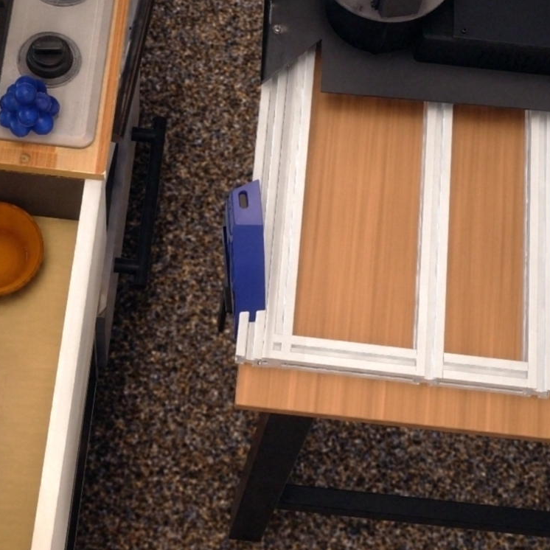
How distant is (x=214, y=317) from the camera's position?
5.232 ft

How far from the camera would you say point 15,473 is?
1062 mm

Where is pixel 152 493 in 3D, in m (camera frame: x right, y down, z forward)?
(-0.132, 0.235, 1.511)

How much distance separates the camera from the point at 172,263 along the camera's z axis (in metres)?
1.61

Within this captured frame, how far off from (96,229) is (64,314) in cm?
8.5

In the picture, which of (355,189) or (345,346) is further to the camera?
(355,189)

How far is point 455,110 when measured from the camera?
111.6cm

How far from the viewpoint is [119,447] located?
1526 mm

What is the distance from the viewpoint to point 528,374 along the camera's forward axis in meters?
1.02

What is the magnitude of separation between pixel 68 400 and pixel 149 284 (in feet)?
1.97

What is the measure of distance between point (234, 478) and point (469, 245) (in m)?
0.55

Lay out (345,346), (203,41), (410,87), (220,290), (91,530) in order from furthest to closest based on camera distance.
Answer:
(203,41) → (220,290) → (91,530) → (410,87) → (345,346)

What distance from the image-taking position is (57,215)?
3.732 feet

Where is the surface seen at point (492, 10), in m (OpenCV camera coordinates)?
(0.166, -0.202, 1.071)

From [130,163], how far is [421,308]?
0.63m

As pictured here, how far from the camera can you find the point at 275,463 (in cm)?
120.1

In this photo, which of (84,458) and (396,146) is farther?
(84,458)
